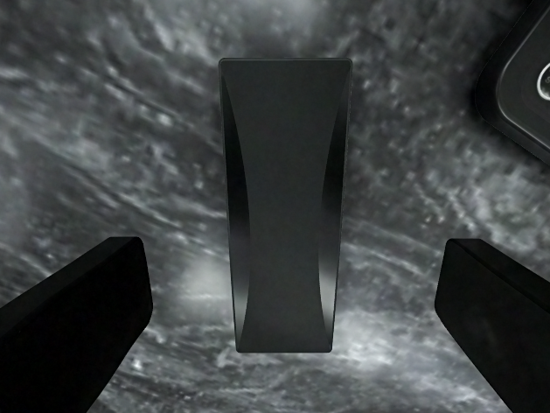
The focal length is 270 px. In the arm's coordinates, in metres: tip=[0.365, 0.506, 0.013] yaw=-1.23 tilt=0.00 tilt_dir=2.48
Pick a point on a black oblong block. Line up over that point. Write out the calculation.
Black oblong block: at (281, 182)
Spot straight below the gripper: (288, 226)
Gap right in the picture ≈ -0.003 m
Gap up in the picture ≈ 0.017 m
Picture right, in the arm's axes = (cos(yaw), sin(yaw)) = (cos(-1.23), sin(-1.23)) = (0.334, -0.942)
Picture up, in the arm's axes = (-sin(yaw), cos(yaw)) = (0.942, 0.334)
Move = gap right × picture right + gap up × picture up = -0.003 × (0.334, -0.942) + 0.017 × (0.942, 0.334) = (0.015, 0.009) m
Goal = tip + move = (0.365, 0.506) + (0.015, 0.009) = (0.380, 0.515) m
Distance to move = √(0.015² + 0.009²) = 0.017 m
Lined up to begin with (within 0.02 m)? 0.017 < 0.02, so yes
